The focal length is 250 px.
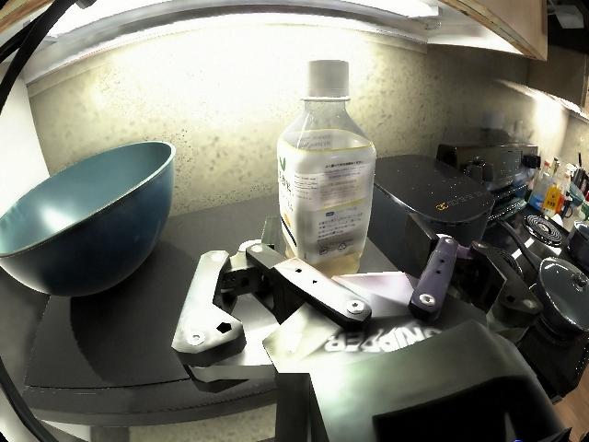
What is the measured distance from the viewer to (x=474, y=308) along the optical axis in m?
0.075

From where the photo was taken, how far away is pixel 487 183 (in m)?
0.580

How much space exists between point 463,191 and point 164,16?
619 millimetres

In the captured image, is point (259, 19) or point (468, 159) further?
point (468, 159)

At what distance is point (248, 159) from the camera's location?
45.6 cm

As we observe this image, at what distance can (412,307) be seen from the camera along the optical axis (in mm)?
72

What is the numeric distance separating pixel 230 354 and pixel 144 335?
0.674ft

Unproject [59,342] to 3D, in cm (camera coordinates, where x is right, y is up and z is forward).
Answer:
(-27.8, -14.3, 17.5)

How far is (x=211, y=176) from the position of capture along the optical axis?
446 mm

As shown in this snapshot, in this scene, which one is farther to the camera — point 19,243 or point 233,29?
point 233,29

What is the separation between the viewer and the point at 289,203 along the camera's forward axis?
166 millimetres

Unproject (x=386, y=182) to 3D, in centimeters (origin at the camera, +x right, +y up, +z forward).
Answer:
(16.7, 7.0, 43.0)

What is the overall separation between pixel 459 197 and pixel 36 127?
2.610 feet

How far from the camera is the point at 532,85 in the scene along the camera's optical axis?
2.035 ft

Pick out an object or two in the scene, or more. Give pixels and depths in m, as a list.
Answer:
- clear glass pan lid (558,275): 0.362 m
- bottle (326,238): 0.167 m
- blue bowl (99,234): 0.166 m
- black frying pan (559,319): 0.302 m

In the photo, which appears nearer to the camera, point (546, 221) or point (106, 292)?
point (106, 292)

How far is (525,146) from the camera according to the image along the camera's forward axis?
0.647m

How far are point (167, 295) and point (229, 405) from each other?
146 mm
